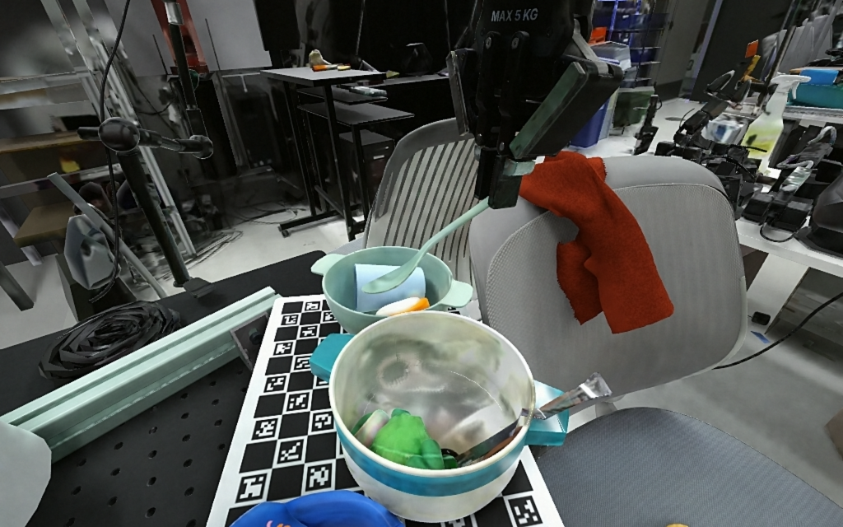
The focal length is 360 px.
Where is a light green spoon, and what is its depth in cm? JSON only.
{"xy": [407, 268], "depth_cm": 26.6}
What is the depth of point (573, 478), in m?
0.571
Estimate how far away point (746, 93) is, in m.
0.940
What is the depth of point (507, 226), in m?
0.401
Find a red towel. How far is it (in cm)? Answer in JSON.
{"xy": [615, 258], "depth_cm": 40.0}
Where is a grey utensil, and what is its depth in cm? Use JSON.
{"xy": [579, 396], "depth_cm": 18.8}
